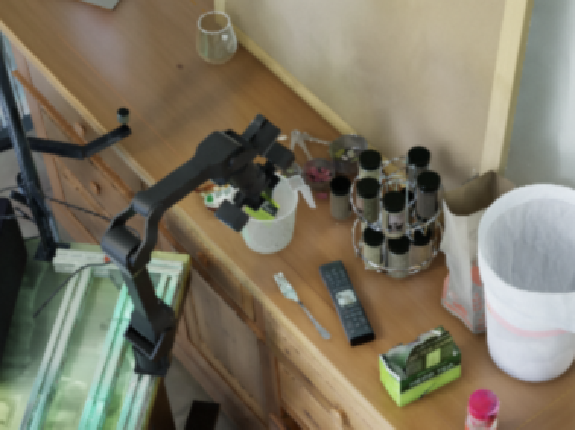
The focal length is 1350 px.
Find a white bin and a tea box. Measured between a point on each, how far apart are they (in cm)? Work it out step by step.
White bin: at (531, 362), depth ≈ 240.8 cm
Tea box: at (428, 347), depth ≈ 236.1 cm
Gap in the image plane ≈ 19.4 cm
Depth gap = 240.8 - 236.1 = 4.7 cm
Total distance = √(gap in the image plane² + depth gap²) = √(19.4² + 4.7²) = 20.0 cm
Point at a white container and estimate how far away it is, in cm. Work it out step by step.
Pixel: (562, 260)
Edges: (548, 183), (548, 337)
Apparent size = 337 - 183 = 154 px
Real size ≈ 26.7 cm
Distance from the camera = focal length · real size / apparent size = 1350 · 26.7 / 154 = 234.1 cm
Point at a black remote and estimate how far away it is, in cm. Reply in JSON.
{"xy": [338, 287], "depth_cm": 261.0}
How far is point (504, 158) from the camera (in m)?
2.454
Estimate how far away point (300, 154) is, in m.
2.879
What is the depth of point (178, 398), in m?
3.544
